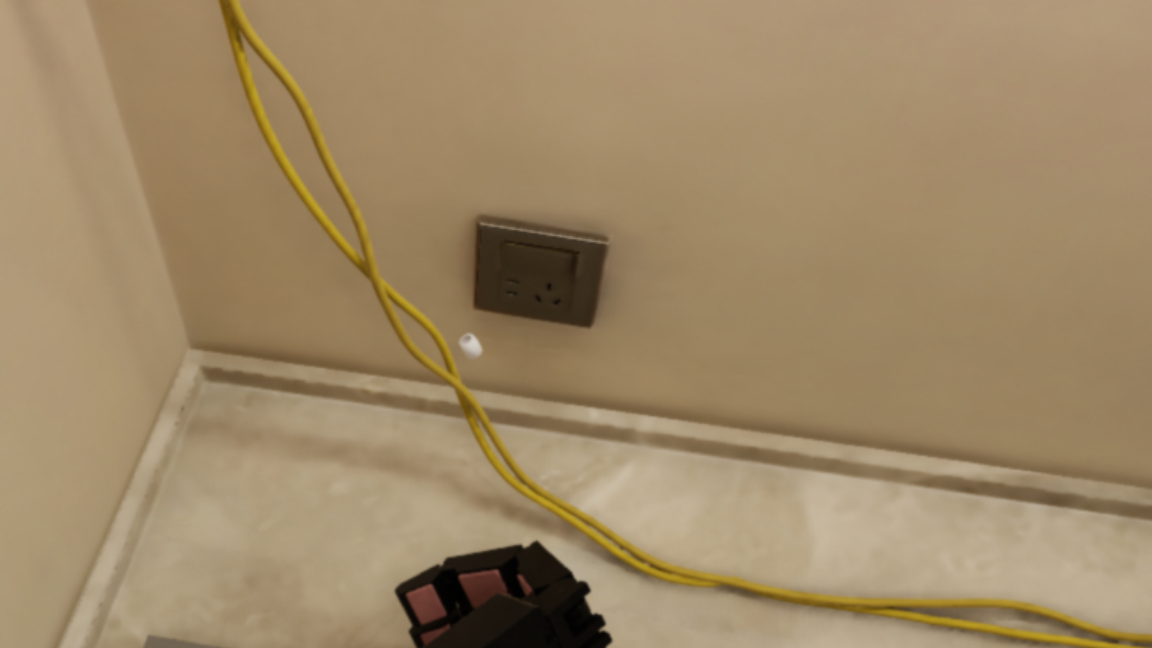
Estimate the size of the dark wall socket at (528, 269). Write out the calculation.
True span: about 9.1 cm
Edge pixels: (475, 261), (602, 281)
Apparent span = sqrt((602 - 475)^2 + (281 - 261)^2) = 129 px
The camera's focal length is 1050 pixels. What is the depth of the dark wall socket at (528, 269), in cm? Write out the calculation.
Depth = focal length * true span / apparent span = 1050 * 9.1 / 129 = 74.1 cm
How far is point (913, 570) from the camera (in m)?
0.79
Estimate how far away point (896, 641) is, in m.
0.76
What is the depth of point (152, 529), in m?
0.80
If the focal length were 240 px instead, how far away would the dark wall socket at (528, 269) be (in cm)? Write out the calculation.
Depth = focal length * true span / apparent span = 240 * 9.1 / 129 = 16.9 cm
